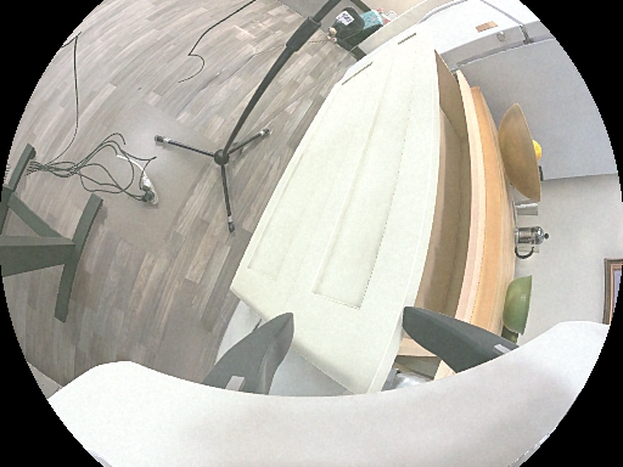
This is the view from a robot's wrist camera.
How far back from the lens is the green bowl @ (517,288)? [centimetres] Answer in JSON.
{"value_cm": 34.3}
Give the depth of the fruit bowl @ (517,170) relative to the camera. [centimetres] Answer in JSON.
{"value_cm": 38.6}
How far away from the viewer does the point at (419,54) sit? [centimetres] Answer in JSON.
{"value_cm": 29.2}
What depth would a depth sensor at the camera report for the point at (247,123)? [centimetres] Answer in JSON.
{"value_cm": 93.5}
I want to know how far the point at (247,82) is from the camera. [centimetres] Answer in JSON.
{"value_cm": 92.7}
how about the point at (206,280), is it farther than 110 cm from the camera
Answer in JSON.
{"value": false}
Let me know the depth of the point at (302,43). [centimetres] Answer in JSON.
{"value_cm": 27.2}
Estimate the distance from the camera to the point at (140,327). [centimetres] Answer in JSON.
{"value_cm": 63.8}
